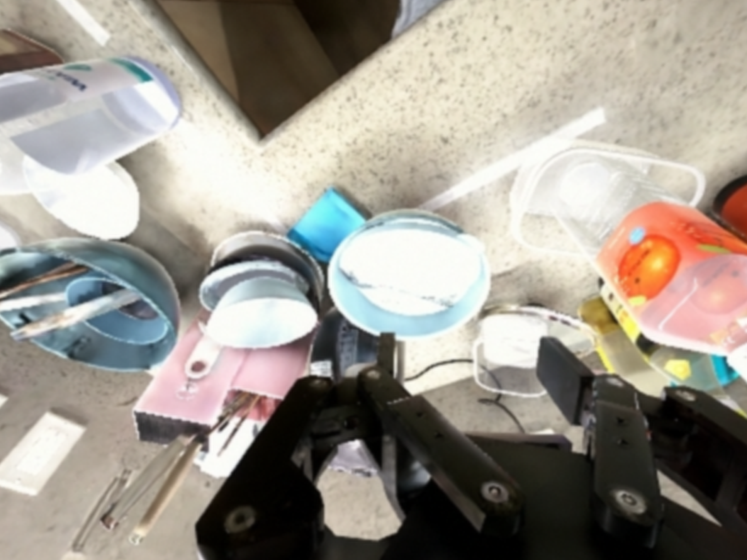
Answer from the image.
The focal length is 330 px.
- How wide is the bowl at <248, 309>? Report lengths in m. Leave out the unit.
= 0.141
